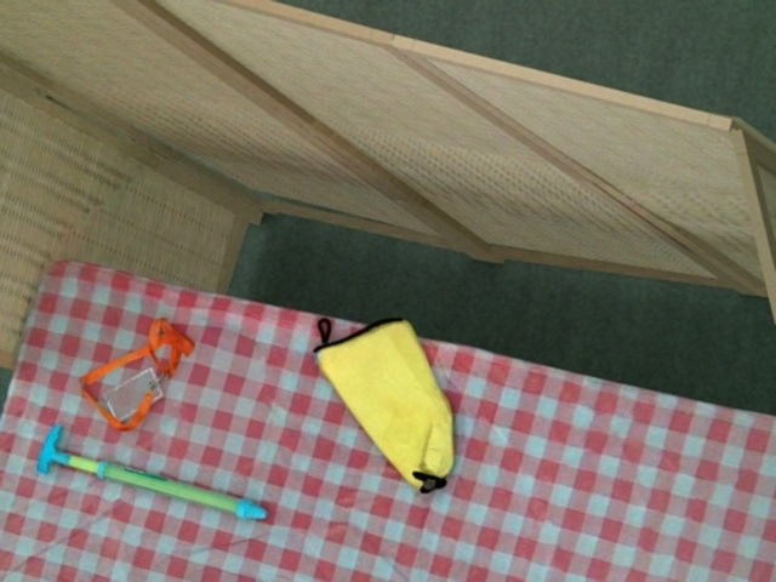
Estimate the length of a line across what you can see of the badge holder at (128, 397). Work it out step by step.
Physical size ≈ 10.1 cm
Edge pixels: (109, 409), (161, 379)
Size in the image = √((161 − 109)² + (409 − 379)²) = 60 px
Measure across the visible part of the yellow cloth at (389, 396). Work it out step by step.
Physical size ≈ 14.2 cm
Edge pixels: (357, 421), (430, 367)
Size in the image = √((430 − 357)² + (421 − 367)²) = 91 px
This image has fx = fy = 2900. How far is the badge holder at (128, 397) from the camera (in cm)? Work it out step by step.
Distance from the camera = focal length × physical size / size in the image = 2900 × 10.1 / 60 = 488.2 cm
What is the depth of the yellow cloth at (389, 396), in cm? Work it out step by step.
Distance from the camera = focal length × physical size / size in the image = 2900 × 14.2 / 91 = 452.5 cm
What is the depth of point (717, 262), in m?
4.793
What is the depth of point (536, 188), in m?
4.540
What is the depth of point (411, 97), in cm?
403.0
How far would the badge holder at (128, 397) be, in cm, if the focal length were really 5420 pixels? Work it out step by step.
Distance from the camera = focal length × physical size / size in the image = 5420 × 10.1 / 60 = 912.4 cm
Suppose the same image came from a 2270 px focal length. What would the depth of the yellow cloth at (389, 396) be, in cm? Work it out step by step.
Distance from the camera = focal length × physical size / size in the image = 2270 × 14.2 / 91 = 354.2 cm
